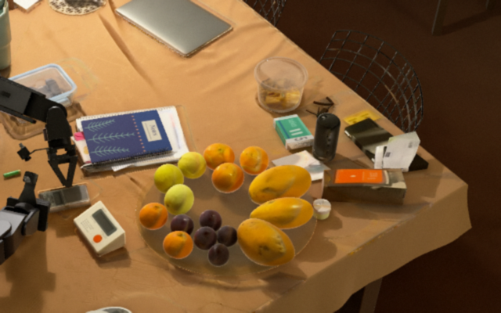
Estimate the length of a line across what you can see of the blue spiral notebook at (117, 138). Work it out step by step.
Actual size ≈ 21.2 cm
Edge pixels: (86, 144), (165, 131)
Size in the image = √((165 − 86)² + (144 − 131)²) = 80 px
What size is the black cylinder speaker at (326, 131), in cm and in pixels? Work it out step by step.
Actual size ≈ 13.7 cm
Edge pixels: (322, 162), (329, 113)
Size in the image = √((329 − 322)² + (162 − 113)²) = 49 px
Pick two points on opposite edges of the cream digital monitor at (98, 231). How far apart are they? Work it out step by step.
Actual size ≈ 8.5 cm
Edge pixels: (86, 241), (115, 220)
Size in the image = √((115 − 86)² + (241 − 220)²) = 36 px
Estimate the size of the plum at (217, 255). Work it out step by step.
Actual size ≈ 5.4 cm
Edge pixels: (210, 263), (226, 247)
Size in the image = √((226 − 210)² + (263 − 247)²) = 23 px
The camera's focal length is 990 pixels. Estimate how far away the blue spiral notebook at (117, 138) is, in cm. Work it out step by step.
Depth = focal length × actual size ÷ size in the image = 990 × 21.2 ÷ 80 = 262.4 cm
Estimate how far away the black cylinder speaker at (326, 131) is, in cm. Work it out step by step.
Depth = focal length × actual size ÷ size in the image = 990 × 13.7 ÷ 49 = 276.8 cm
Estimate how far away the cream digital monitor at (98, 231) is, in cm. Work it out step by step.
Depth = focal length × actual size ÷ size in the image = 990 × 8.5 ÷ 36 = 233.8 cm
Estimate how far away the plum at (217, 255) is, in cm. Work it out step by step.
Depth = focal length × actual size ÷ size in the image = 990 × 5.4 ÷ 23 = 232.4 cm
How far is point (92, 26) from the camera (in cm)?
301.2
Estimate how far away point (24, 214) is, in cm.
227.5
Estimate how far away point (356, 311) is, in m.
2.984
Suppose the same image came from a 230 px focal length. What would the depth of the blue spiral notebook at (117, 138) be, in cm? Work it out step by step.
Depth = focal length × actual size ÷ size in the image = 230 × 21.2 ÷ 80 = 61.0 cm
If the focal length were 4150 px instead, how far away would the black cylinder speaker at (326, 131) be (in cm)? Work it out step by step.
Depth = focal length × actual size ÷ size in the image = 4150 × 13.7 ÷ 49 = 1160.3 cm
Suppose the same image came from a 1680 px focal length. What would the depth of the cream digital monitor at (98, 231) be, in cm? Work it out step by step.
Depth = focal length × actual size ÷ size in the image = 1680 × 8.5 ÷ 36 = 396.7 cm
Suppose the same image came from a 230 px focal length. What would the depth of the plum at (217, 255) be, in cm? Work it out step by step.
Depth = focal length × actual size ÷ size in the image = 230 × 5.4 ÷ 23 = 54.0 cm
